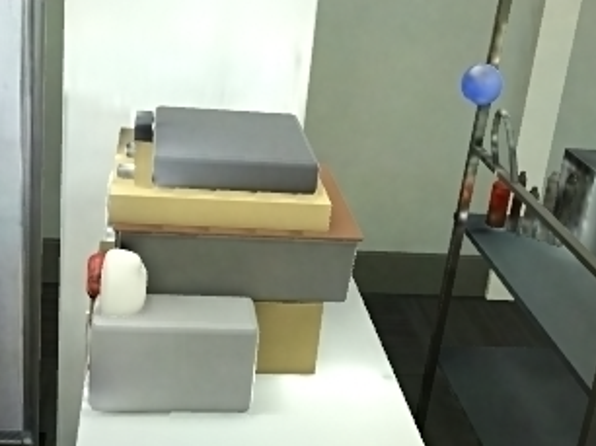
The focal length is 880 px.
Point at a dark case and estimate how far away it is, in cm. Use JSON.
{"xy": [221, 156], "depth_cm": 120.2}
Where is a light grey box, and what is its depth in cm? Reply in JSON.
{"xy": [223, 341], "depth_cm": 116.0}
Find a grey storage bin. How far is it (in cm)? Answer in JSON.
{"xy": [176, 263], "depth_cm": 121.2}
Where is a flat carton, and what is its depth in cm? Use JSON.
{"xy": [283, 209], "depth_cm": 120.6}
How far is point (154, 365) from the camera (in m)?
1.16
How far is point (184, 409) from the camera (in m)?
1.19
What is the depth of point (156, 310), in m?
1.18
